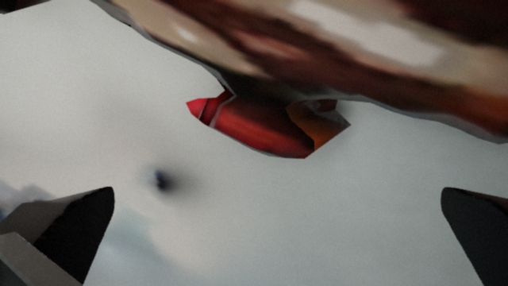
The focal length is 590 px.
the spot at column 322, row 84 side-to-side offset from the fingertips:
Right by 2 cm.
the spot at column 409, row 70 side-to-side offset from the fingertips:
Right by 5 cm.
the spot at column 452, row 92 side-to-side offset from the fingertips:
Right by 7 cm.
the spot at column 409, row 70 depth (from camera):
22 cm.
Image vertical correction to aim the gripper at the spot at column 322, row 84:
Up.
